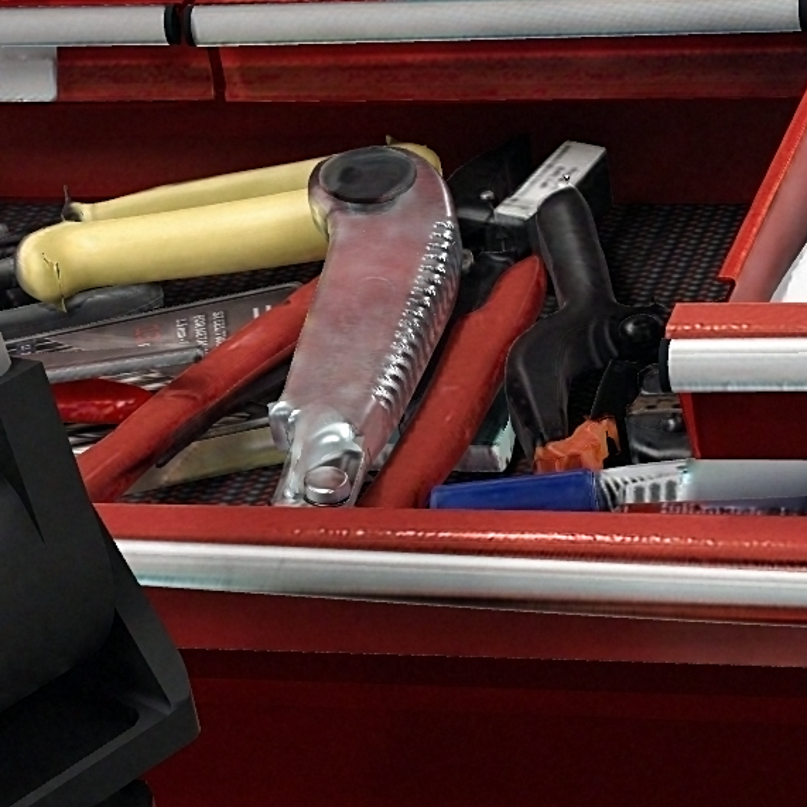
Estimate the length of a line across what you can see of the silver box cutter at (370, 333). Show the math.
Physical span ≈ 3.3 cm
Edges: (305, 321), (436, 345)
Span in pixels = √((436 − 305)² + (345 − 321)²) = 133 px
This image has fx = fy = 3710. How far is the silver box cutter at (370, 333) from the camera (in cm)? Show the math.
Distance from the camera = focal length × physical span / span in pixels = 3710 × 3.3 / 133 = 92.1 cm
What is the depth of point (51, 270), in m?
0.99
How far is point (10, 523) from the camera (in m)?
0.67
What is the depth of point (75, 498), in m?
0.67
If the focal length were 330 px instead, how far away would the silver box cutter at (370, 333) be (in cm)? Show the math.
Distance from the camera = focal length × physical span / span in pixels = 330 × 3.3 / 133 = 8.2 cm
